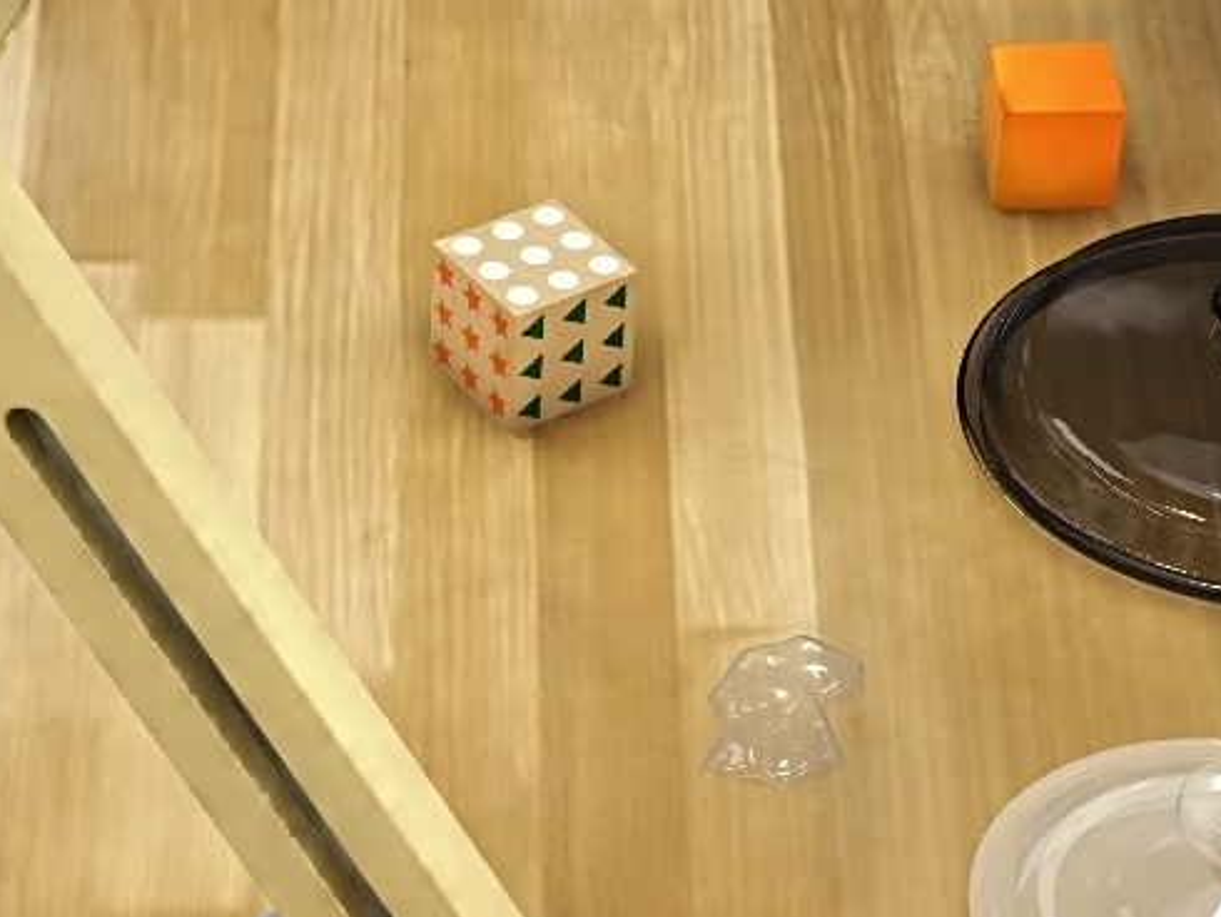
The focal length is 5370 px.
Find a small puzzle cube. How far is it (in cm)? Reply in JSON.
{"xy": [502, 325], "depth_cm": 105.5}
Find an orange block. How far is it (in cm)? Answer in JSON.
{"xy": [1052, 103], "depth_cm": 111.6}
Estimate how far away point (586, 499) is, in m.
1.053
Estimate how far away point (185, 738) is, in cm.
78.4
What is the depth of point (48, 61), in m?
1.171
